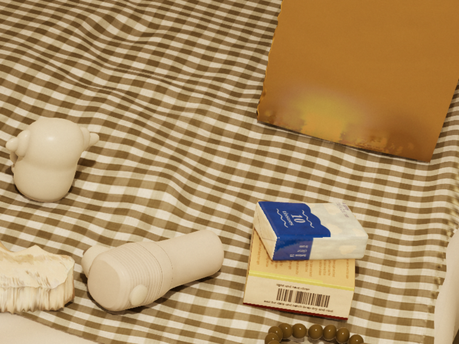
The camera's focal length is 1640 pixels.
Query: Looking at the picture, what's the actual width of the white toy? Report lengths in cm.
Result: 5.4 cm.
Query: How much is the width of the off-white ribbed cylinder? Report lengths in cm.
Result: 4.0 cm.
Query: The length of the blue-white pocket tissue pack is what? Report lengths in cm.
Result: 7.9 cm.
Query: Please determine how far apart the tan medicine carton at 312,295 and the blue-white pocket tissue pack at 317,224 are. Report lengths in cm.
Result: 5.6 cm.
